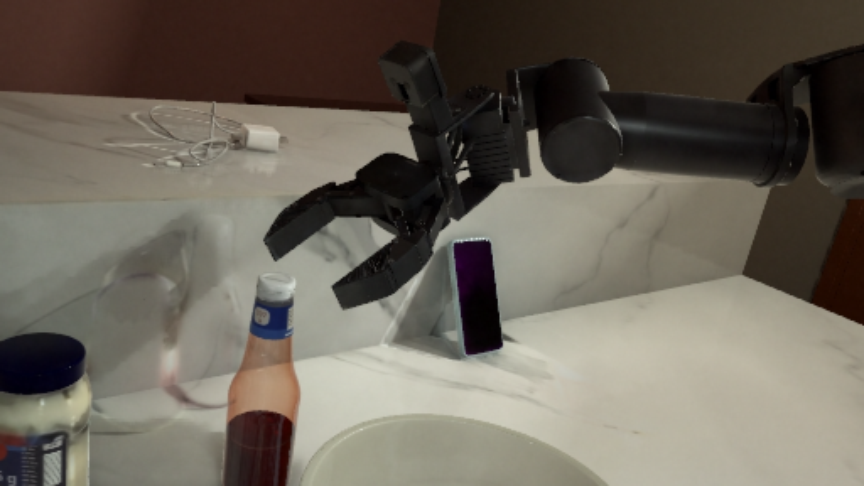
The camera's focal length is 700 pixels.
Longest side of the black phone — how long? Answer in a sentence.
=> It measures roughly 0.160 m.
How far is the red ketchup bottle at (262, 414) from me, looking through this camera? Answer in a sentence.
=> That's 0.583 m.
Estimate depth: the white charger at (260, 135). Tell me briefly.
=> Roughly 0.920 m from the viewpoint.
